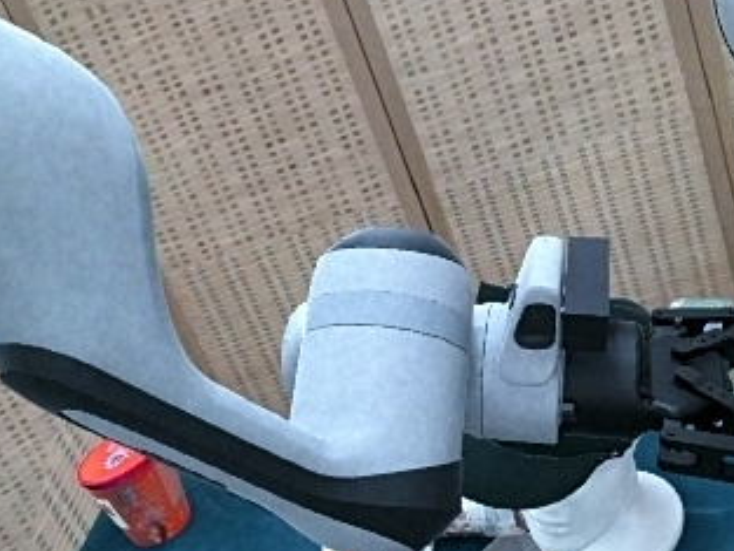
Query: How far back from the lens is the red tub at (167, 509)? Measure in metres.
Result: 1.17
Query: what is distance of the surface at (631, 388) to the camera
Measure in metres.
Result: 0.54
Query: Work out how far the red tub at (167, 509) is from the surface at (369, 378). Measure in metres.
Result: 0.79
Query: I want to know how far the surface at (627, 437) is from the camera. Measure in metres.
Result: 0.56
